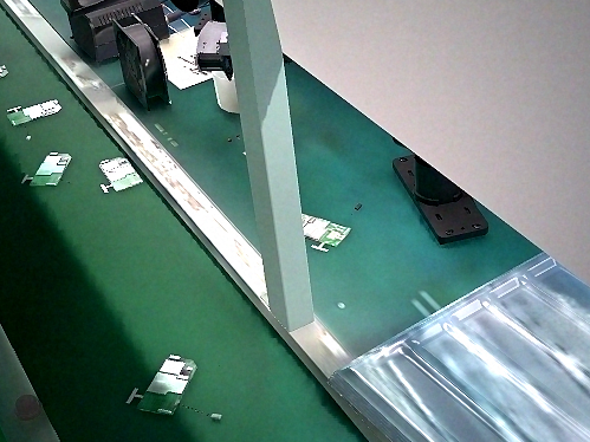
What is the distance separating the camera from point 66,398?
47.32 inches

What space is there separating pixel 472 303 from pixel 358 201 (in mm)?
311

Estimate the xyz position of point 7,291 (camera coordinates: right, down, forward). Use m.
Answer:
(-0.386, 0.095, 1.374)

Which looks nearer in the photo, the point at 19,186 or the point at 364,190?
the point at 364,190

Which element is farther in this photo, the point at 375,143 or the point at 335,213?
the point at 375,143

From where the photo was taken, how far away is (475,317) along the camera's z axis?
1.16m

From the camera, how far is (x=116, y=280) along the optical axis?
1373mm

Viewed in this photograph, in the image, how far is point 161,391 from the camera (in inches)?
46.95

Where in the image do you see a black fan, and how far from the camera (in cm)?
(149,83), 165.9 cm

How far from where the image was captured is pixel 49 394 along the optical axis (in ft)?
3.97

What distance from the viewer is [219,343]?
4.126 ft

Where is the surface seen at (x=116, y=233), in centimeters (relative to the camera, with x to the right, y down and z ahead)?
(-25.5, 1.8, 145.9)

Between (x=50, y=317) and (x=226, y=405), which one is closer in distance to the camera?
(x=226, y=405)

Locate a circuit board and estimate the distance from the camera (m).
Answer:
(177, 374), 1.213 m

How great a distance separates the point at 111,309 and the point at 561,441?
598 mm

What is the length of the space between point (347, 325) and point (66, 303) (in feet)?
1.24

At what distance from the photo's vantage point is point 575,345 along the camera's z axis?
1.11 metres

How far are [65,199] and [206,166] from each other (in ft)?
0.71

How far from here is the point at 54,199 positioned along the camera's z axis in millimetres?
1543
